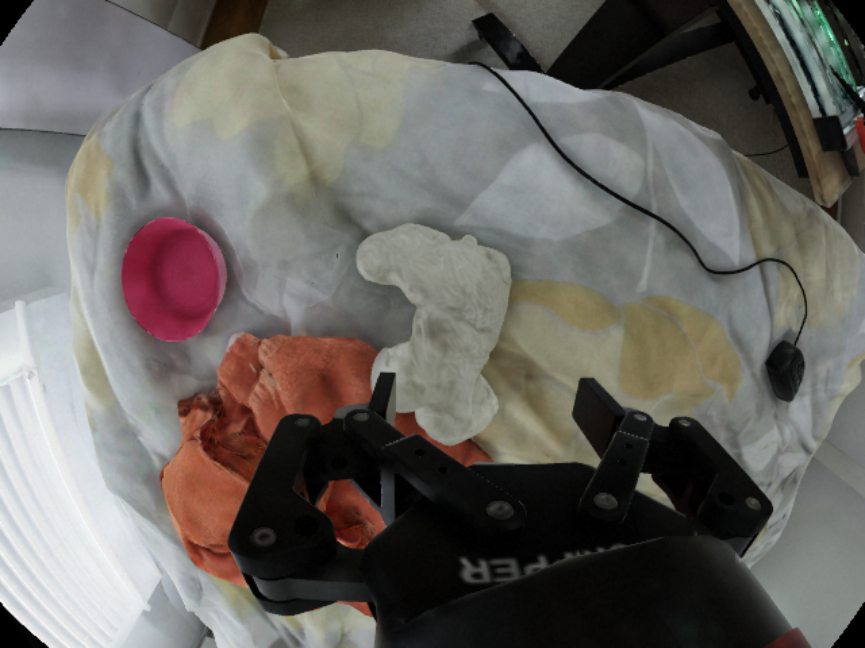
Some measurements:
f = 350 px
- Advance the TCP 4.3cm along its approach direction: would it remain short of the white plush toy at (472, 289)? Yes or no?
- yes
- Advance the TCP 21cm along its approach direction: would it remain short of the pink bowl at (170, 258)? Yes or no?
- no
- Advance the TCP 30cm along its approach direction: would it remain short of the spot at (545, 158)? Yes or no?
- no
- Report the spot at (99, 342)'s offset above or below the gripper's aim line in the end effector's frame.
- down 1.7cm
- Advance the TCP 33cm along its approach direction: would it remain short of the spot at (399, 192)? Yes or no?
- no
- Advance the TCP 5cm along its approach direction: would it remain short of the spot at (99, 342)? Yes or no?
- yes
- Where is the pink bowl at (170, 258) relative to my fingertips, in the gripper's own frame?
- left 30.3cm / up 5.9cm / forward 15.4cm
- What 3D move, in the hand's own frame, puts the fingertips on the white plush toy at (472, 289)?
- right 0.2cm / up 3.2cm / forward 8.2cm
